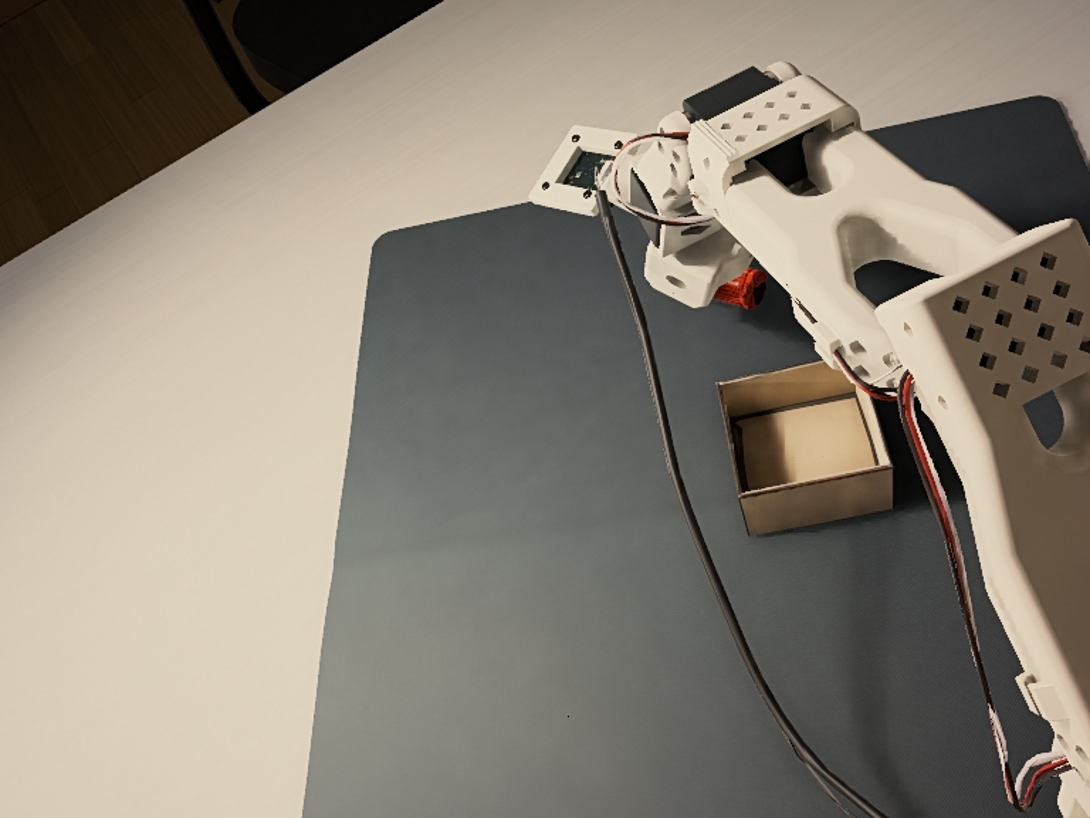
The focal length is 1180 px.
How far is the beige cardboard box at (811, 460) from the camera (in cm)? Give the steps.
Actual size ≈ 7.3 cm
Opposite edges: (792, 365), (824, 522)
Size in the image = √((824 − 792)² + (522 − 365)²) = 160 px
Depth = focal length × actual size ÷ size in the image = 1180 × 7.3 ÷ 160 = 53.8 cm
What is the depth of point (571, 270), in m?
0.658
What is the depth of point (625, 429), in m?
0.580
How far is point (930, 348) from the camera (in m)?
0.292
